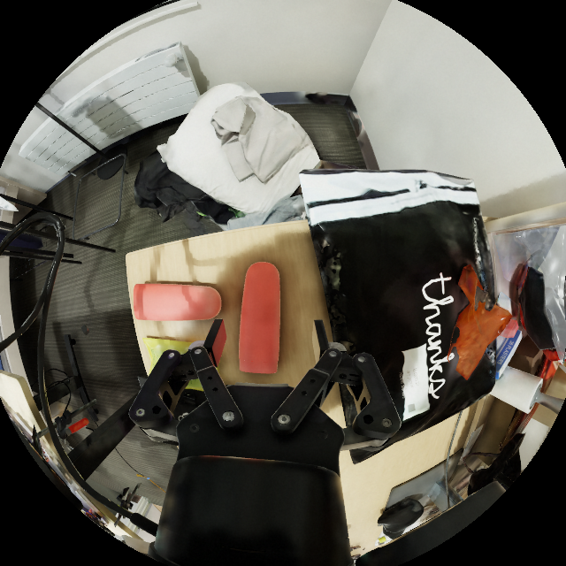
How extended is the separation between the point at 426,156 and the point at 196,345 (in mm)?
894

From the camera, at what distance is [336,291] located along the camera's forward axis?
0.209 m

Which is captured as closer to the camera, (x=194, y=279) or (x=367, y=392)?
(x=367, y=392)

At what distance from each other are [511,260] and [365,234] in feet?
1.041

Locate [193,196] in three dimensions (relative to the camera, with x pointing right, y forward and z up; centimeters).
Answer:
(-37.0, 76.3, 35.5)

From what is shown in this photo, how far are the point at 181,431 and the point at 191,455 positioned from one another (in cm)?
1.4

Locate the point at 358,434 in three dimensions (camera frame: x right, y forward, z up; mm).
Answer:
(37, 80, -75)

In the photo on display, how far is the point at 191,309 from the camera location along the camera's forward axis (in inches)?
7.83

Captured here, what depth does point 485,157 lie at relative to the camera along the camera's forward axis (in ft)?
1.020

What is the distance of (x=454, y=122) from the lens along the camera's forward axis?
0.363 m

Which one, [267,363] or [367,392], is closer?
[367,392]

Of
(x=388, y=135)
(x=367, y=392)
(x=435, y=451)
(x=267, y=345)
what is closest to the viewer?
(x=367, y=392)

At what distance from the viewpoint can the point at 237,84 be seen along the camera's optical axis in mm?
559

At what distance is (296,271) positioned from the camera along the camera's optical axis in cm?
22.6

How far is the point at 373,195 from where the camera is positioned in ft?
0.697

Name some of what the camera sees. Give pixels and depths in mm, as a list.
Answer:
- black plastic bag (388,225): 209 mm
- grey cloth (246,124): 547 mm
- white lint roller (493,392): 208 mm
- white pillow (195,149): 596 mm

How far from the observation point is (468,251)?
0.215m

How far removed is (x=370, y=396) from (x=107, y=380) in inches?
62.01
